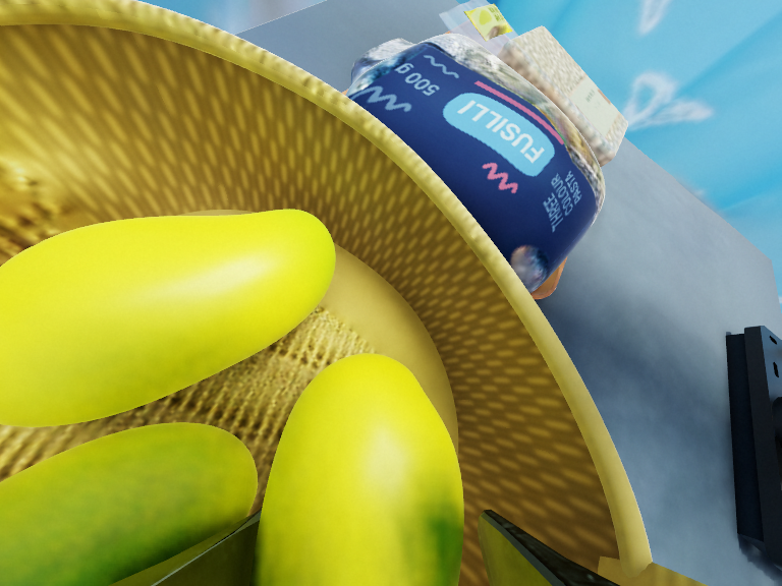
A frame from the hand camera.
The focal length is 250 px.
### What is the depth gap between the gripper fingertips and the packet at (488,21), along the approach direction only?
The packet at (488,21): 23.0 cm.

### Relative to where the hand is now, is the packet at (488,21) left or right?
That's right.

